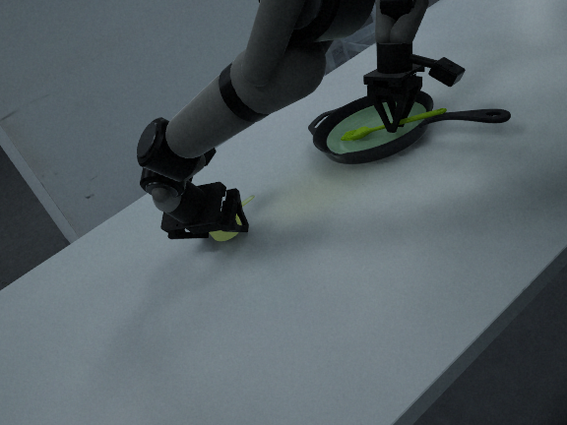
**At what distance from the camera does the point at (280,396) appear? Use a full sentence.**
Seen from the camera, the point at (280,396) lies at a depth of 58.2 centimetres.

**When you look at this photo, can you tell me which of the two, the green silicone basting brush at pixel (362,132) or the point at (378,243), is positioned farther away from the camera that took it? Use a full sentence.**
Of the green silicone basting brush at pixel (362,132) and the point at (378,243), the one farther from the camera is the green silicone basting brush at pixel (362,132).

**From where this photo was taken, how far away is the point at (408,81)? Use a full sentence.**
The point at (408,81) has a depth from the camera of 86.3 centimetres.

**What's the distance from my viewpoint to the black cast iron frying pan at pixel (352,157)? Use a full sentence.**
The black cast iron frying pan at pixel (352,157) appears at a camera distance of 90.3 centimetres.

**How far away does the point at (436,291) sit from the point where this was shot? Use a full sentence.**
The z-distance from the camera to the point at (436,291) is 61.9 centimetres.

